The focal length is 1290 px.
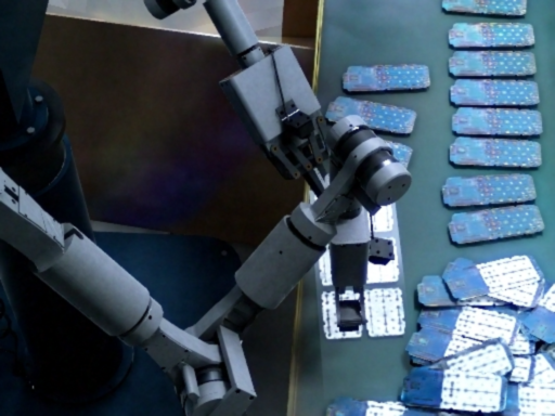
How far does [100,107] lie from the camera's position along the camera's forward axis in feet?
7.80

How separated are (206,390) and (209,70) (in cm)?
100.6

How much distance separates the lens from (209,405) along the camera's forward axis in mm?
1306

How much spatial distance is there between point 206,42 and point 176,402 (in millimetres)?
607

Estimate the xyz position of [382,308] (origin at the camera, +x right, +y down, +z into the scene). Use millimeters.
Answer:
(133, 127, 1642)

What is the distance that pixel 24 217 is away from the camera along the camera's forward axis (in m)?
1.20

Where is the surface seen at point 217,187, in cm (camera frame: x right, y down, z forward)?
(-11.7, -3.9, 250.9)

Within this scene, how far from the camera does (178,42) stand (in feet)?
7.17

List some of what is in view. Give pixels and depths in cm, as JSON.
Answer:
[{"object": "stickered board", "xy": [505, 277], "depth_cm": 165.1}]

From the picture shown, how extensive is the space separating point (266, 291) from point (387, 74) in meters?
0.61

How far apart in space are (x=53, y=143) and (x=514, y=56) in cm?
67.9

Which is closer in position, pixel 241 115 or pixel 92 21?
pixel 241 115

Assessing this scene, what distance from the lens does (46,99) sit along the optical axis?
1.73 meters

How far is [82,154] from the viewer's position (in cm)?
251.2

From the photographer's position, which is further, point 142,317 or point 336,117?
point 336,117

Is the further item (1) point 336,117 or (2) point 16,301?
(2) point 16,301

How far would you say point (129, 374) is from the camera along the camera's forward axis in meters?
2.21

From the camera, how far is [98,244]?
236.7 centimetres
